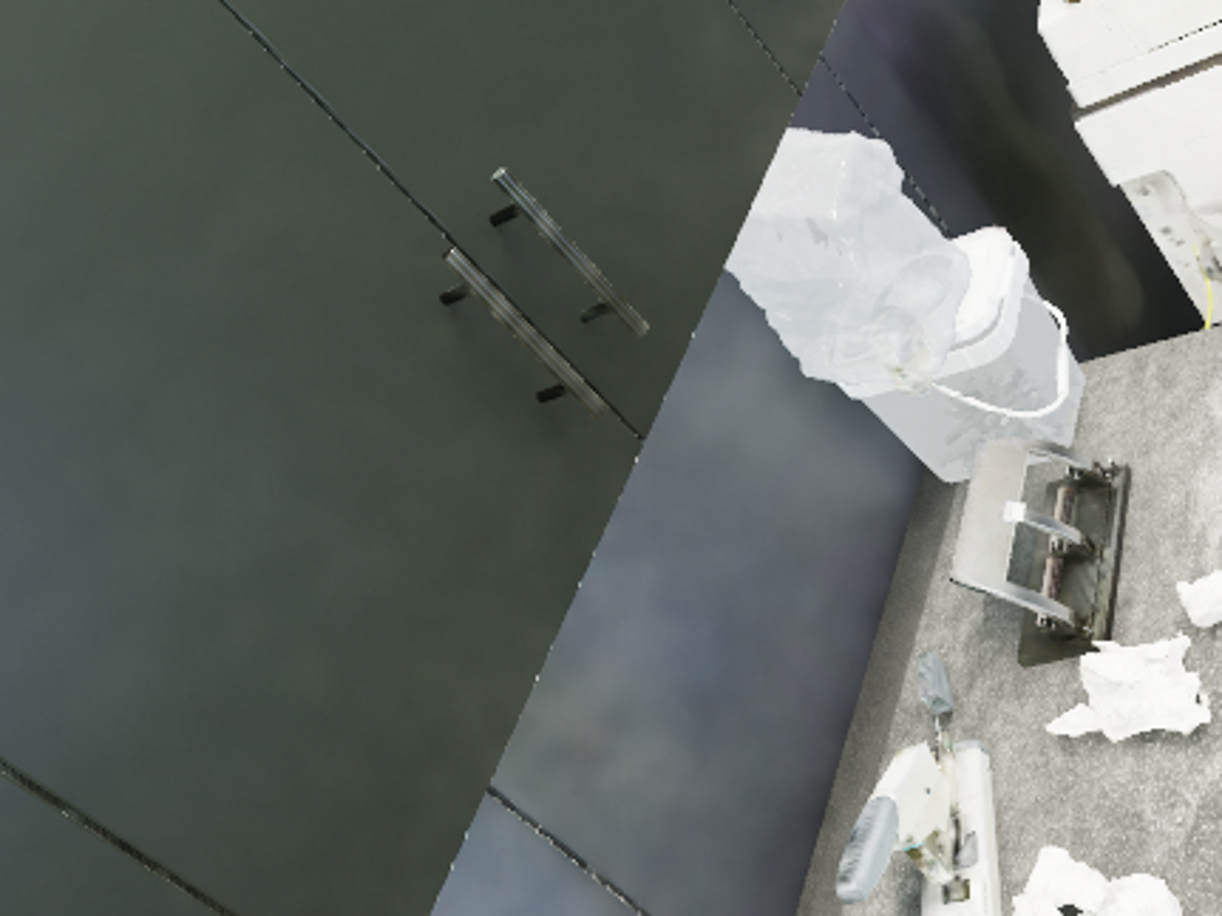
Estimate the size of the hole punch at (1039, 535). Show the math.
True size ~ 26.5 cm
Edges: (1023, 667), (1051, 442)
Size in pixels = sqrt((1051 - 1023)**2 + (667 - 442)**2) = 227 px
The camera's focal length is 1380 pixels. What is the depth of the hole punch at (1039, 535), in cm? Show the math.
Depth = focal length * true size / size in pixels = 1380 * 26.5 / 227 = 161.1 cm
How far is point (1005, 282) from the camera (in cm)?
161.5
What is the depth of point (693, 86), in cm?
114.7
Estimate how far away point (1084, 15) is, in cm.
181.5
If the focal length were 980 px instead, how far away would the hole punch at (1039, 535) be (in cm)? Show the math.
Depth = focal length * true size / size in pixels = 980 * 26.5 / 227 = 114.4 cm
